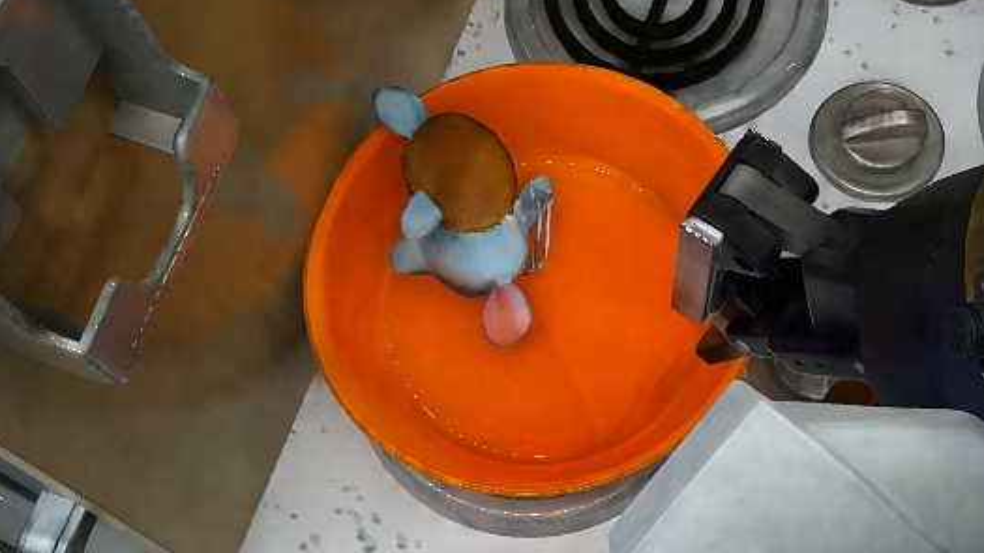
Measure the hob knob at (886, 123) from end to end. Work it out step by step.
Real size: about 3.6 cm
Endpoints: (864, 170), (902, 93)
Size in pixels = sqrt((902 - 864)^2 + (170 - 93)^2) = 86 px
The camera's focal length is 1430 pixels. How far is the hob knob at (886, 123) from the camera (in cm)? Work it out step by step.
Distance = focal length * real size / size in pixels = 1430 * 3.6 / 86 = 59.9 cm
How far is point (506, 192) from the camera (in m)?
0.497
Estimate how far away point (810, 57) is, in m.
0.586
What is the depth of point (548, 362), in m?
0.516
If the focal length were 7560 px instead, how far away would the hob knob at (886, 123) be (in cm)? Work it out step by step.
Distance = focal length * real size / size in pixels = 7560 * 3.6 / 86 = 316.5 cm
